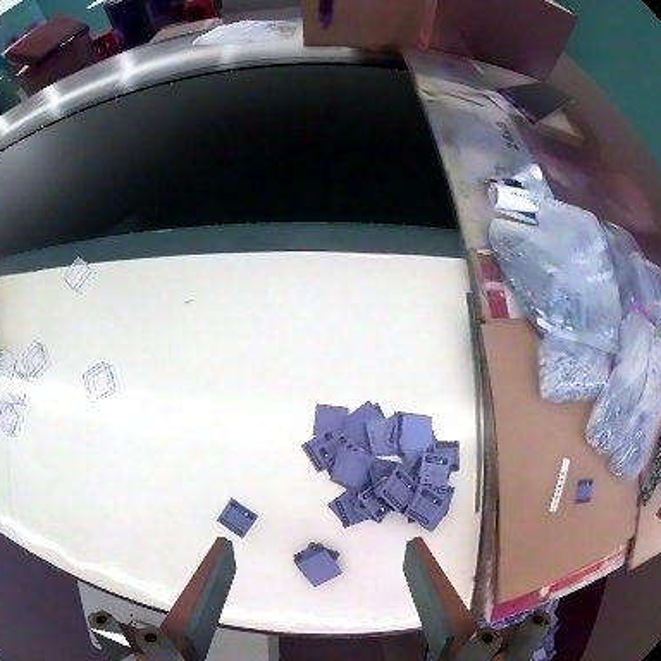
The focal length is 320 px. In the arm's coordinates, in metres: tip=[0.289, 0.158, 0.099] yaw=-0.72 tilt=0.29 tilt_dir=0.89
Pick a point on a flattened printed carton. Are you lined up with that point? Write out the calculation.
Flattened printed carton: at (544, 596)
Where the gripper would land: (321, 486)
Offset right in the picture ≈ 0.263 m
Offset up in the picture ≈ -0.176 m
Picture right, in the arm's axes = (cos(yaw), sin(yaw)) = (cos(-0.72), sin(-0.72)) = (0.752, -0.659)
Picture up, in the arm's axes = (-sin(yaw), cos(yaw)) = (0.659, 0.752)
Move = offset right × picture right + offset up × picture up = 0.263 × (0.752, -0.659) + (-0.176) × (0.659, 0.752) = (0.082, -0.306) m
Target = tip + move = (0.289, 0.158) + (0.082, -0.306) = (0.371, -0.148) m
Length of the move = √(0.082² + (-0.306)²) = 0.317 m
Lined up (within 0.02 m)? 0.317 ≥ 0.02, so no
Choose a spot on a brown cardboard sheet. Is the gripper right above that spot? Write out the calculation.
Brown cardboard sheet: at (520, 443)
Where the gripper would land: (321, 486)
Offset right in the picture ≈ 0.205 m
Offset up in the picture ≈ 0.029 m
Picture right, in the arm's axes = (cos(yaw), sin(yaw)) = (cos(-0.72), sin(-0.72)) = (0.752, -0.659)
Picture up, in the arm's axes = (-sin(yaw), cos(yaw)) = (0.659, 0.752)
Move = offset right × picture right + offset up × picture up = 0.205 × (0.752, -0.659) + 0.029 × (0.659, 0.752) = (0.173, -0.113) m
Target = tip + move = (0.289, 0.158) + (0.173, -0.113) = (0.462, 0.045) m
Length of the move = √(0.173² + (-0.113)²) = 0.207 m
Lined up (within 0.02 m)? 0.207 ≥ 0.02, so no
